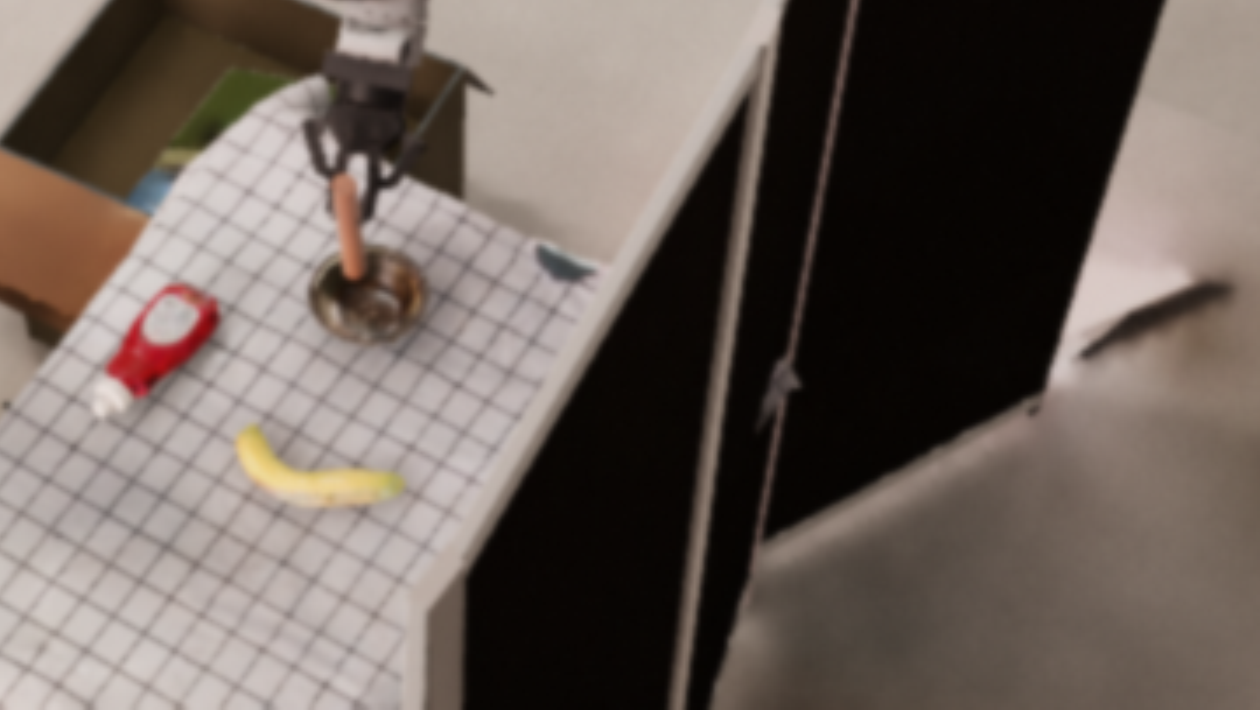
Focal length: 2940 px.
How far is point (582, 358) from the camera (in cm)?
199.4
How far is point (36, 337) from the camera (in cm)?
407.2
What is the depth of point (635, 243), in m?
2.05
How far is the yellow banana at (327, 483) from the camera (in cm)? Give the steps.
True span ~ 15.8 cm
Opposite edges: (238, 451), (377, 501)
Span in pixels = sqrt((377 - 238)**2 + (501 - 451)**2) = 148 px
Distance = focal length * true span / span in pixels = 2940 * 15.8 / 148 = 313.9 cm
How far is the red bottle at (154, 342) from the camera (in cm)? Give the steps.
True span ~ 14.1 cm
Opposite edges: (117, 380), (206, 292)
Span in pixels = sqrt((206 - 117)**2 + (380 - 292)**2) = 125 px
Distance = focal length * true span / span in pixels = 2940 * 14.1 / 125 = 331.6 cm
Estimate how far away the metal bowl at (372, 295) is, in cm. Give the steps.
True span ~ 13.2 cm
Opposite edges: (308, 295), (429, 295)
Span in pixels = 429 - 308 = 121 px
Distance = focal length * true span / span in pixels = 2940 * 13.2 / 121 = 320.7 cm
